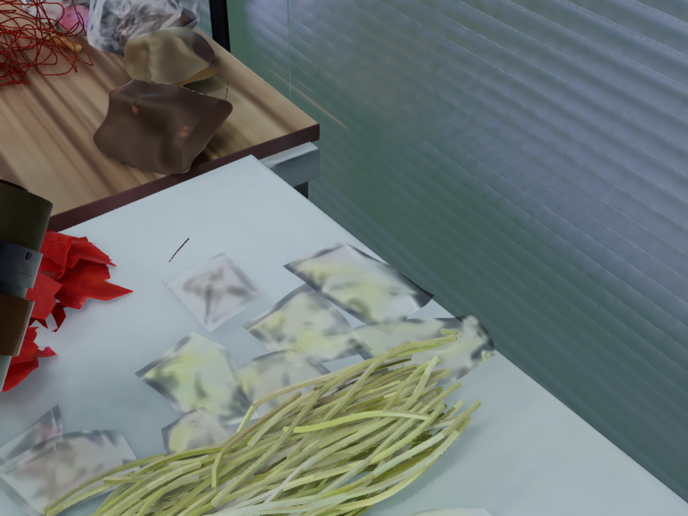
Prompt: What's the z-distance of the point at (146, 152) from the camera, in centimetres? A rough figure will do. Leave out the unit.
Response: 85

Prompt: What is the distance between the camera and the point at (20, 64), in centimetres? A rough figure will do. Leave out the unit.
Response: 102

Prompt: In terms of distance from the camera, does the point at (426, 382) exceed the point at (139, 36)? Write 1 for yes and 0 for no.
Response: 0

